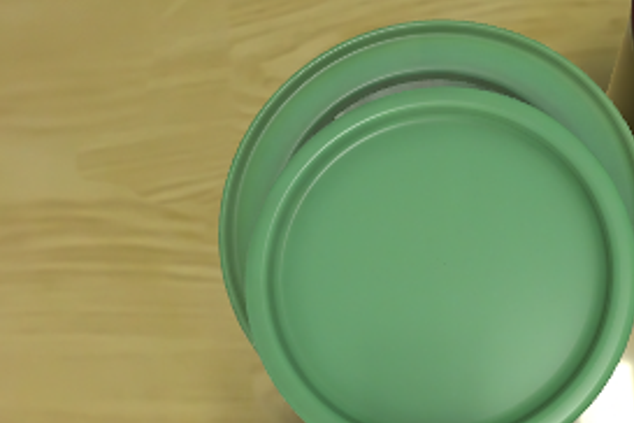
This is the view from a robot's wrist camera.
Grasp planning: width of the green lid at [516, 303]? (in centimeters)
8.7
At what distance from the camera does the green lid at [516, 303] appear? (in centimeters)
14.5
